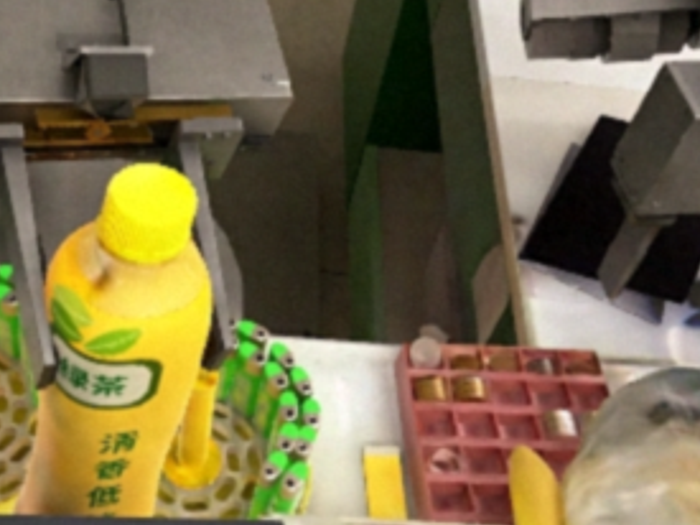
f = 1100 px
> What is the depth value of the surface at (383, 138)? (Unit: cm) Digits only.
181.9
> the camera and the yellow drink bottle near (92, 437) less than 20 cm apart? Reply YES or NO.
NO.
> Along the viewing direction, how far away is the surface at (194, 475)? (Unit: cm) Digits only.
70.8
> Identify the one closer to the camera: the surface at (691, 87) or the surface at (271, 243).
surface at (691, 87)
> How far does the banana near (538, 490) lie from the point of view of this shot? (Unit: cm) Digits only.
68.0
> distance from camera to the surface at (464, 42)? (Unit: cm) Digits only.
120.8
> which one is more distant the surface at (154, 75) or the surface at (199, 421)
surface at (199, 421)
